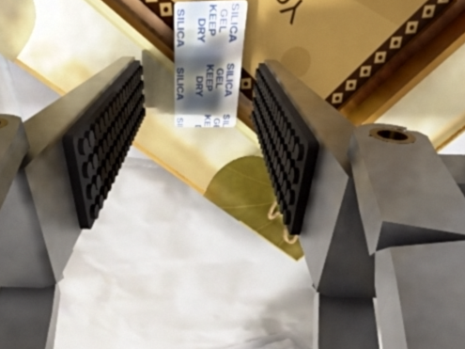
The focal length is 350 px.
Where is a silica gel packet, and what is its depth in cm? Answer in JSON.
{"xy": [210, 23], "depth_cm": 12.6}
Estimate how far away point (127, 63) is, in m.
0.112
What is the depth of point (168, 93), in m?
0.143
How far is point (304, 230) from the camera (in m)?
0.068
